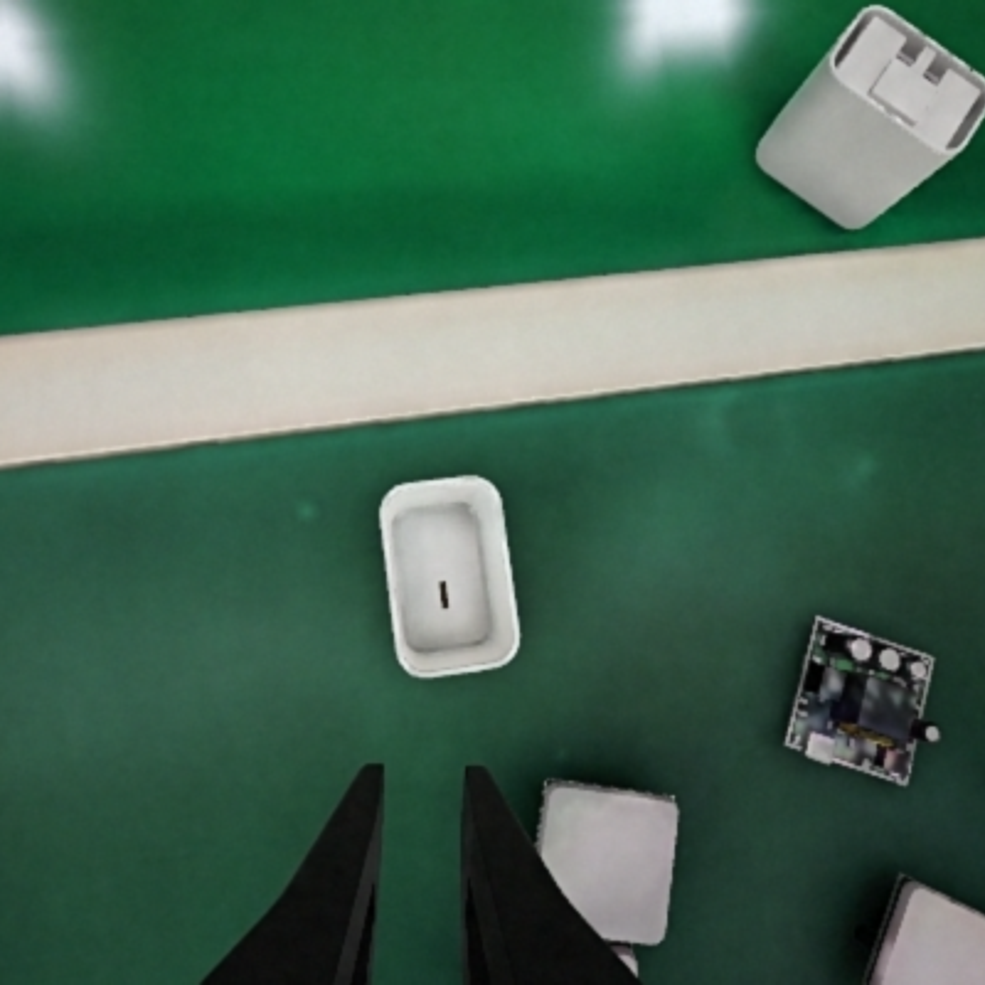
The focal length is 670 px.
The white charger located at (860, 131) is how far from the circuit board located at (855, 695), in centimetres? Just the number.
16.2

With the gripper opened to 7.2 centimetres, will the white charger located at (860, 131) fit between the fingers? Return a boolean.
true

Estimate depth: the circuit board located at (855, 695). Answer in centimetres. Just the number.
19.1

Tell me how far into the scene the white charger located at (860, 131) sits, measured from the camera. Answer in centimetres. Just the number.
19.3

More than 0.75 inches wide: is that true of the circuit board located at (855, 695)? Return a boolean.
true

